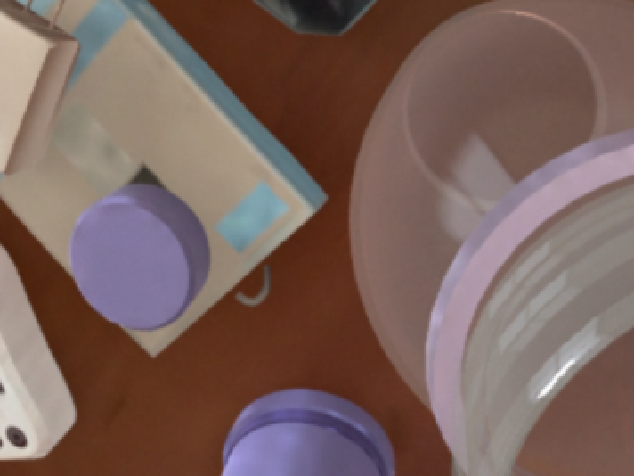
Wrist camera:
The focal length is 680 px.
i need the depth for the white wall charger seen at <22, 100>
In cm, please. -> Approximately 21.8 centimeters
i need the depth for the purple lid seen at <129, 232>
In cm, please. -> Approximately 23.2 centimeters
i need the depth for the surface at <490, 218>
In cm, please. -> Approximately 6.4 centimeters
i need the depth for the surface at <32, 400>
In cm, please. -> Approximately 28.1 centimeters
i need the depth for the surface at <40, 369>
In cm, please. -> Approximately 29.3 centimeters
